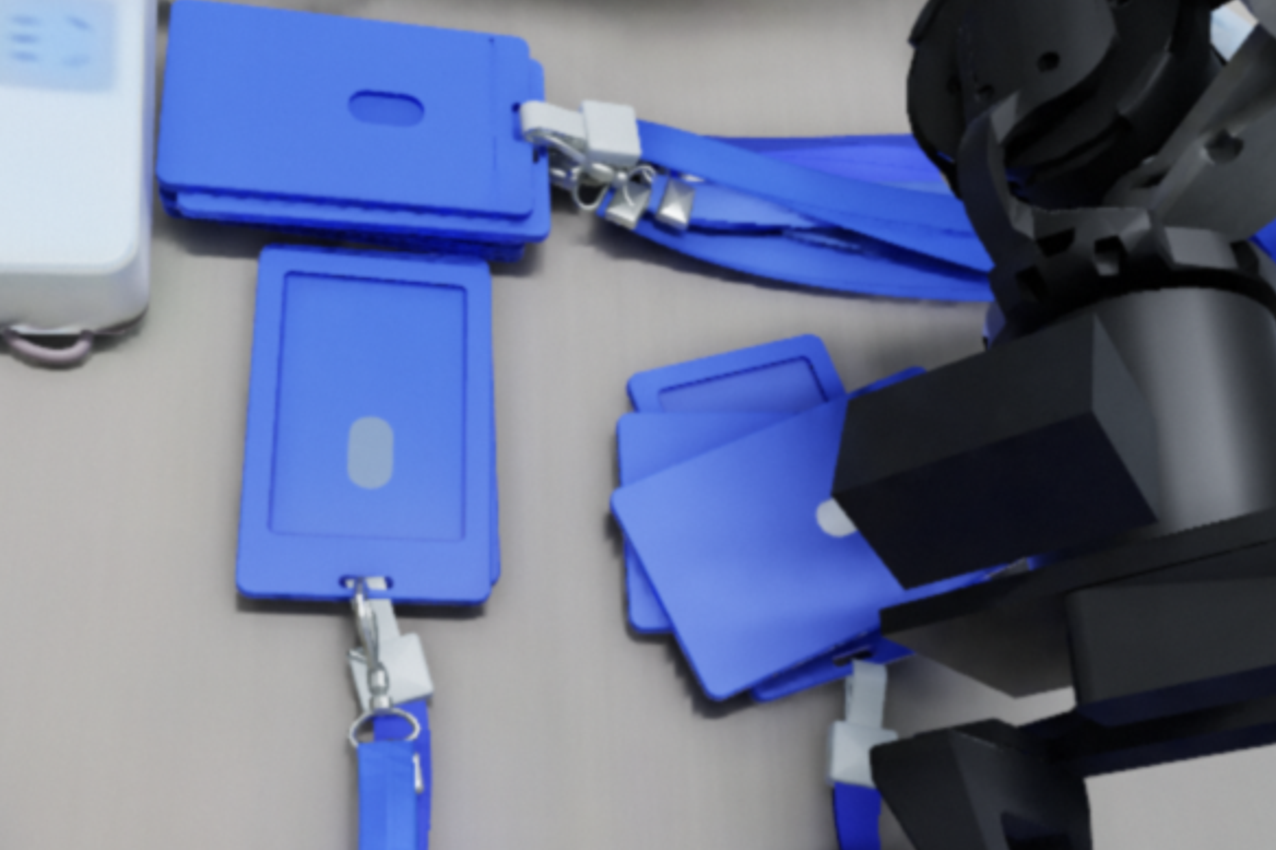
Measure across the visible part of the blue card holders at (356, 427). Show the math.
True size ≈ 6.9 cm
Opposite edges: (247, 423), (491, 432)
Apparent size = √((491 - 247)² + (432 - 423)²) = 244 px
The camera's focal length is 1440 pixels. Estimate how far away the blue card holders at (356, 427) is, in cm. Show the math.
Depth = focal length · true size / apparent size = 1440 · 6.9 / 244 = 40.7 cm
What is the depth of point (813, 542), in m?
0.421
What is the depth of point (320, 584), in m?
0.390
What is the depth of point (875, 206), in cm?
47.8
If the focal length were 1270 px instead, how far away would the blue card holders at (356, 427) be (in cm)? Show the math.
Depth = focal length · true size / apparent size = 1270 · 6.9 / 244 = 35.9 cm
